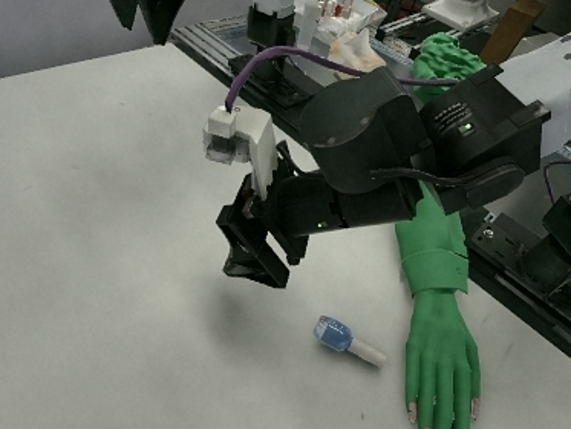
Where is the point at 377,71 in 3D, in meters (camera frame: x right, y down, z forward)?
(0.058, -0.091, 0.229)

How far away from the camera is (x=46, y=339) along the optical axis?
367mm

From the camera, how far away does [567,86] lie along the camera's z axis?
0.23 m

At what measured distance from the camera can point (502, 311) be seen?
1.660 ft

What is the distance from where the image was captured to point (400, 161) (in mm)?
252

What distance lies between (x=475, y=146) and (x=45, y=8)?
2.628ft

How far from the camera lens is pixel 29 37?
2.206ft

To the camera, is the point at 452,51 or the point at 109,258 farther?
the point at 452,51

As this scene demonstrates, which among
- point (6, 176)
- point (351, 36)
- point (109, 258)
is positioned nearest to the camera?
point (109, 258)

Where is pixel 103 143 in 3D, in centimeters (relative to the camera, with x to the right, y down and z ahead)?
(-30.4, -11.8, 57.4)

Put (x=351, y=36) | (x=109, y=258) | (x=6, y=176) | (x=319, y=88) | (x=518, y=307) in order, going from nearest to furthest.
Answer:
(x=109, y=258)
(x=6, y=176)
(x=518, y=307)
(x=319, y=88)
(x=351, y=36)

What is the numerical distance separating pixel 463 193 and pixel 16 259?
0.49 meters

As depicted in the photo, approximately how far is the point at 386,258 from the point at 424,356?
0.15 metres

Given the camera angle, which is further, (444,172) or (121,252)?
(121,252)

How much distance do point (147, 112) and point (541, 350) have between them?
0.72m

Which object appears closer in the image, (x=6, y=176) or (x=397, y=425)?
(x=397, y=425)

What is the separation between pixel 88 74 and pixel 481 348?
2.694ft

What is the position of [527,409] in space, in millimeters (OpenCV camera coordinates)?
(285, 232, 421)

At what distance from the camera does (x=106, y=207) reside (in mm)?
493

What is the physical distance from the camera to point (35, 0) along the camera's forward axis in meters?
0.65

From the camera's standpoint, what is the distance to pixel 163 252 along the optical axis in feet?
1.52

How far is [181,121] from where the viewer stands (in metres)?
0.65

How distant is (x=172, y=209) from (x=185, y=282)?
12.6 cm
